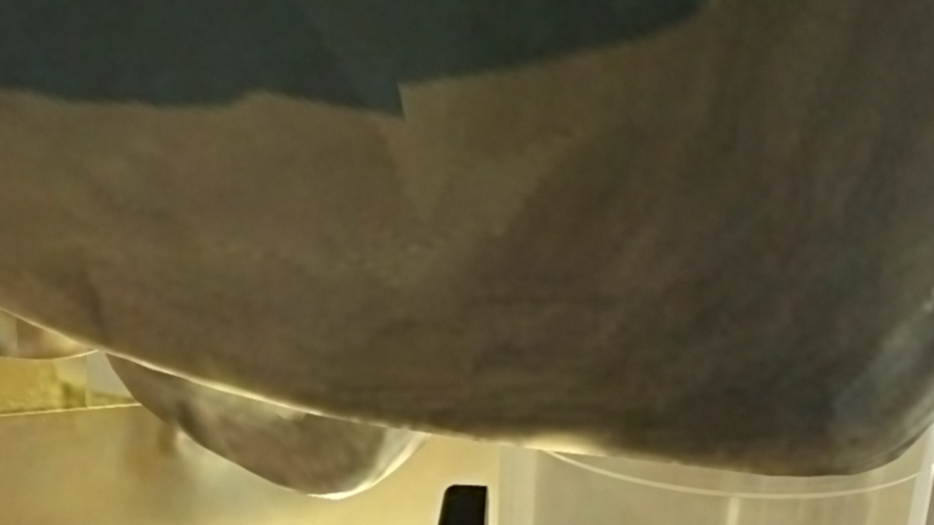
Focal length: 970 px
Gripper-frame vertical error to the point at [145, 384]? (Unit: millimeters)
You'd move 13 mm up.
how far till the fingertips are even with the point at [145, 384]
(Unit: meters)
Around 0.033 m forward.
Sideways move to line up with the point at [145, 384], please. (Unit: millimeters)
From here, 108 mm to the left.
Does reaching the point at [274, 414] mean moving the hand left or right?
left
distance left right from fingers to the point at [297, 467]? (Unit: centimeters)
It comes to 7.4 cm to the left.
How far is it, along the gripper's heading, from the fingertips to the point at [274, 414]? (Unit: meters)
0.016 m ahead.
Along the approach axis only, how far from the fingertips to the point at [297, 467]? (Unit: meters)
That'd be 0.015 m.
